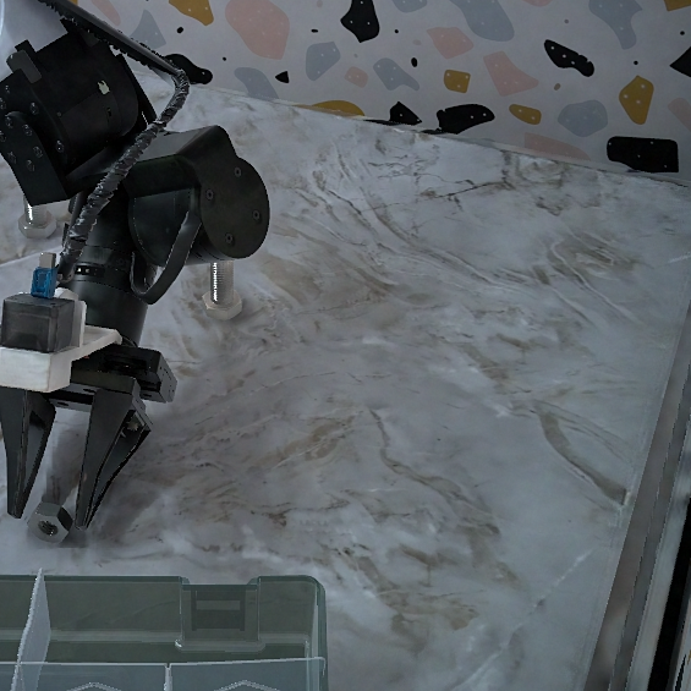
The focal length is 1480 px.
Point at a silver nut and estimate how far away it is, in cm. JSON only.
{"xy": [47, 510], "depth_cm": 83.2}
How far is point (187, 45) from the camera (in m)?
1.30
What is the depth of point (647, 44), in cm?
113.2
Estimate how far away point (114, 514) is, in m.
0.86
